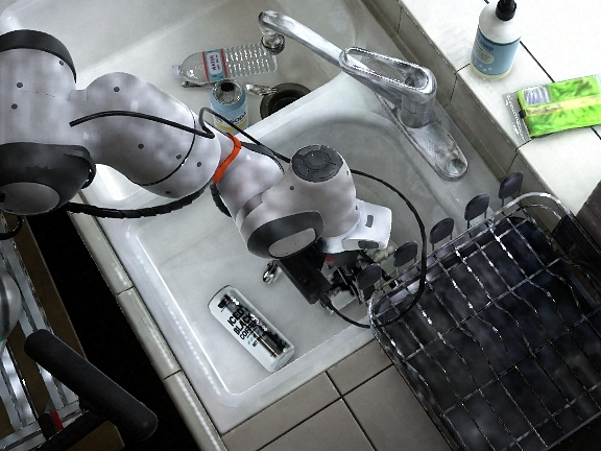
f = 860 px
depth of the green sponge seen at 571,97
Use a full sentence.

As far as I can tell, the green sponge seen at 571,97 is 1.25 m from the camera.

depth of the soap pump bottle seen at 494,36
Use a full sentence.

As far as I can tell, the soap pump bottle seen at 494,36 is 1.18 m from the camera.

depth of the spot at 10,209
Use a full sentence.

As far as I can tell, the spot at 10,209 is 0.91 m from the camera.

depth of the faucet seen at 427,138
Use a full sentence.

As far as I can tell, the faucet seen at 427,138 is 1.34 m from the camera.

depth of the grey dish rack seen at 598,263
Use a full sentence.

As far as I can tell, the grey dish rack seen at 598,263 is 1.17 m from the camera.

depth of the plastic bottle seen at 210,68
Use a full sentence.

As far as I can tell, the plastic bottle seen at 210,68 is 1.64 m from the camera.

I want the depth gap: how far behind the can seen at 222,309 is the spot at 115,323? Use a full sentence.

Subtracting the depth of the can seen at 222,309 from that of the spot at 115,323 gives 0.80 m.

